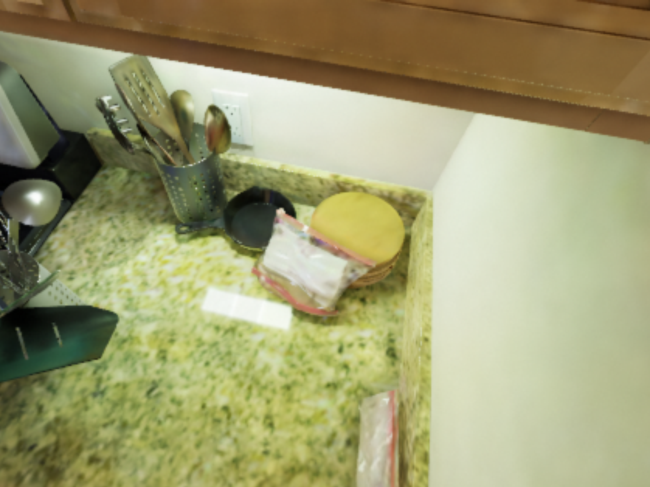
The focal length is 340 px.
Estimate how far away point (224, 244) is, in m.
0.73
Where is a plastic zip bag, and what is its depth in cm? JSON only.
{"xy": [385, 428], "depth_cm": 51.0}
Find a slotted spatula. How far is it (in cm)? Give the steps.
Pixel: (163, 121)
Edge pixels: (142, 120), (170, 104)
Span in pixels = √((170 − 142)² + (120 − 104)²) = 32 px
Actual span ≈ 6.0 cm
Distance from the camera = focal length × actual span / span in pixels = 340 × 6.0 / 32 = 63.8 cm
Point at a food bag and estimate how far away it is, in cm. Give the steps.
Pixel: (315, 287)
Edge pixels: (289, 303), (326, 237)
Span in pixels = √((326 − 289)² + (303 − 237)²) = 76 px
Actual span ≈ 14.0 cm
Distance from the camera = focal length × actual span / span in pixels = 340 × 14.0 / 76 = 62.6 cm
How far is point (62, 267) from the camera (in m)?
0.69
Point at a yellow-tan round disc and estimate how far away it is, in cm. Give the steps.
Pixel: (354, 228)
Edge pixels: (325, 200), (399, 247)
Span in pixels = √((399 − 325)² + (247 − 200)²) = 88 px
Actual span ≈ 17.4 cm
Distance from the camera = focal length × actual span / span in pixels = 340 × 17.4 / 88 = 67.2 cm
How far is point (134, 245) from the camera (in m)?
0.72
